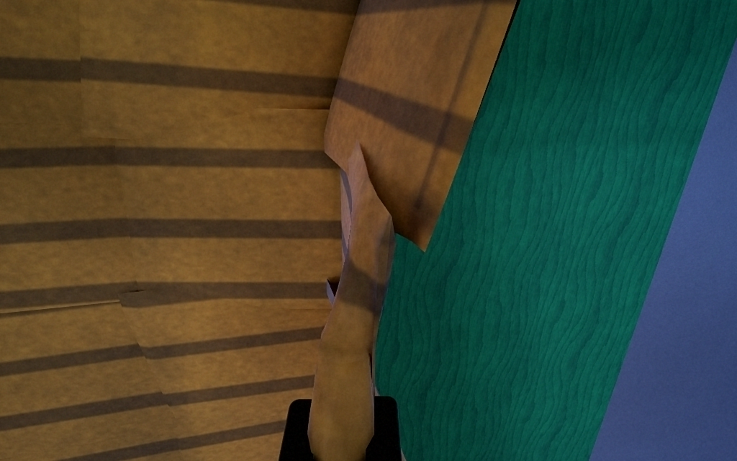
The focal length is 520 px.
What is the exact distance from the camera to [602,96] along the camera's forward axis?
0.202 metres

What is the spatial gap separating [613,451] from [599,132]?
339mm

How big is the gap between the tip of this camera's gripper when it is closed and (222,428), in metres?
0.140

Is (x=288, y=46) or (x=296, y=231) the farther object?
(x=296, y=231)

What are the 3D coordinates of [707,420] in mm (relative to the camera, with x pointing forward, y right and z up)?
(443, 291, -163)

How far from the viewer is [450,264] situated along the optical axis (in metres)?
0.222

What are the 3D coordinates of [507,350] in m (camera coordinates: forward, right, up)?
(0.252, 0.068, -0.058)

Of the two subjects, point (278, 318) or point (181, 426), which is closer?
point (278, 318)

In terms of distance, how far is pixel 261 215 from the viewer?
0.182m

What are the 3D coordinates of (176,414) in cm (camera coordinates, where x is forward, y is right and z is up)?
(22.1, -8.2, -7.9)

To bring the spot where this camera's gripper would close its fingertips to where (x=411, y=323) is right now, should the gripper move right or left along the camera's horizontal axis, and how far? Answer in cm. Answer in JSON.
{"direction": "right", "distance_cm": 2.4}

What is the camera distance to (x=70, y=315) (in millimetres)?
191

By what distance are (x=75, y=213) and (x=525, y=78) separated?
0.167 metres

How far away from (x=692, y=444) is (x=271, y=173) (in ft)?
1.546

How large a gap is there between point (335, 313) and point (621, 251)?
186 millimetres

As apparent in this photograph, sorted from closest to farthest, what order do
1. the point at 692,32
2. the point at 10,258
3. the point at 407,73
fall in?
the point at 407,73, the point at 10,258, the point at 692,32

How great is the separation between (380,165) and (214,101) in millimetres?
77

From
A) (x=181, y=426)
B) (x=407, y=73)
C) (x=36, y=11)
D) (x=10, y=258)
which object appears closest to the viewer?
(x=407, y=73)

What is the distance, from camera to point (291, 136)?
170 mm

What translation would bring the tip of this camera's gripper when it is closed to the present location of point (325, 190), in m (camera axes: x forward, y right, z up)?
(0.069, -0.010, 0.057)

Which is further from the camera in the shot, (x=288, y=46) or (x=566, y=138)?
(x=566, y=138)

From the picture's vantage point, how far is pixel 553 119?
202mm

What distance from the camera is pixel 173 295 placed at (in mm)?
193

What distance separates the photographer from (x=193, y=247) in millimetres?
186

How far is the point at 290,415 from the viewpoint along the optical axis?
10.0 cm

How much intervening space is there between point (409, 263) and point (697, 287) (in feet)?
0.873

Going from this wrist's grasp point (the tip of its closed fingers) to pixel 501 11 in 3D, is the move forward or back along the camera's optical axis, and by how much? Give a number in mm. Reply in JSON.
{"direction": "back", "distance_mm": 23}
